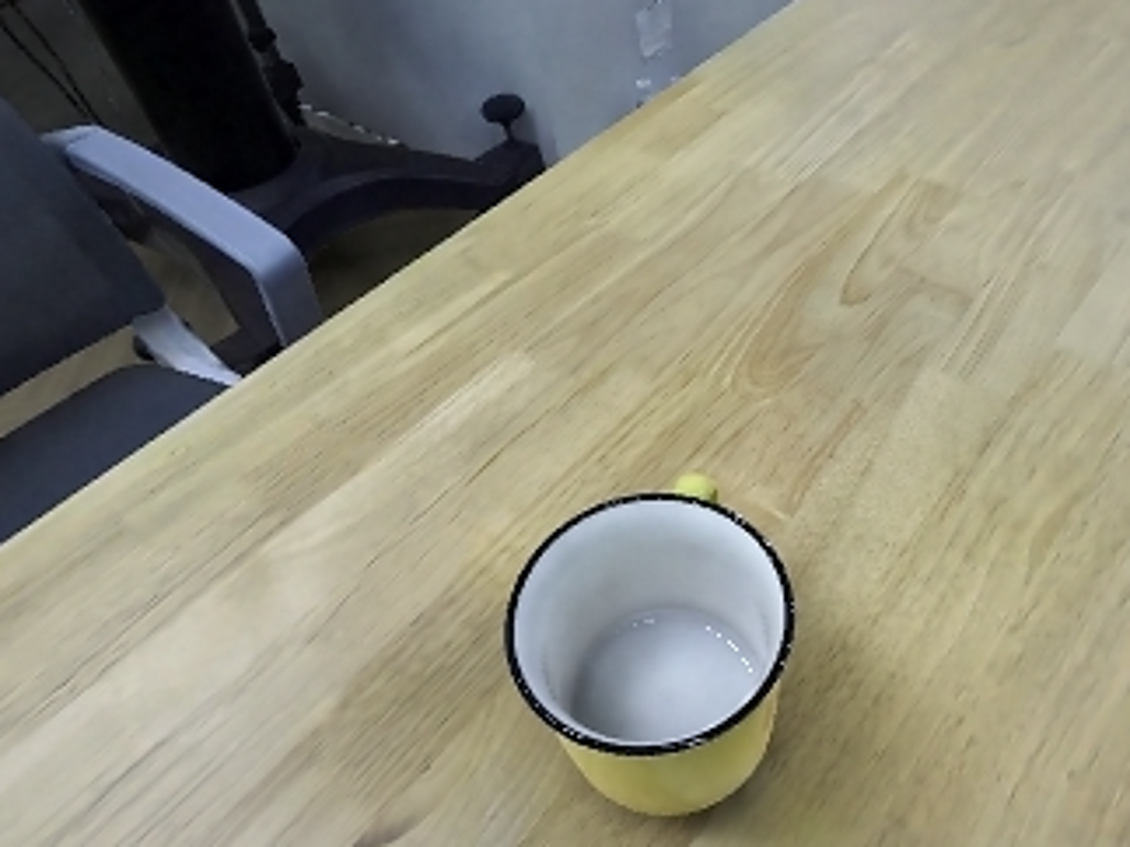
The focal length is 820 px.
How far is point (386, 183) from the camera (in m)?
1.48
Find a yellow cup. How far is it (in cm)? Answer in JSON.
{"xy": [690, 593], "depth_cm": 33.8}
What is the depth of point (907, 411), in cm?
42.9
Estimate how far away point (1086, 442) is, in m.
0.41
